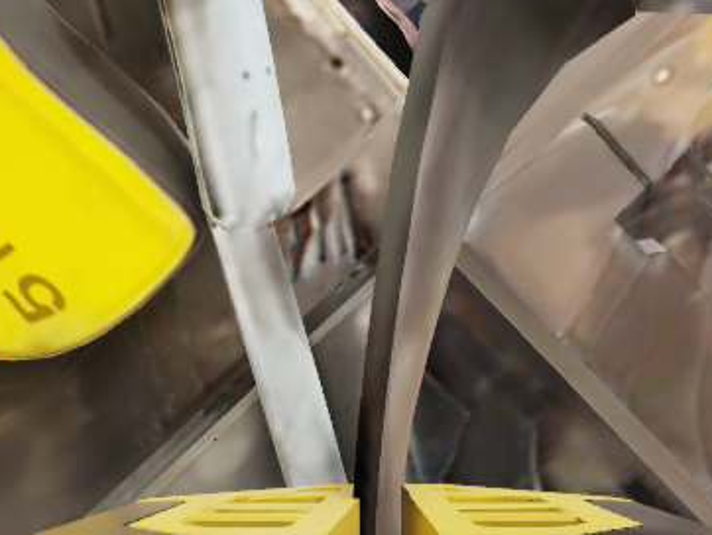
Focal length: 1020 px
- does the gripper need to shift left to line up with the grey hammer at (225,146)
- Yes.
- How far must the end effector move forward until its tips are level with the grey hammer at (225,146)?
- 0.094 m.
- In the eye-in-hand camera, how far vertically is the grey hammer at (225,146) from the gripper's approach line?
- 0.044 m up.
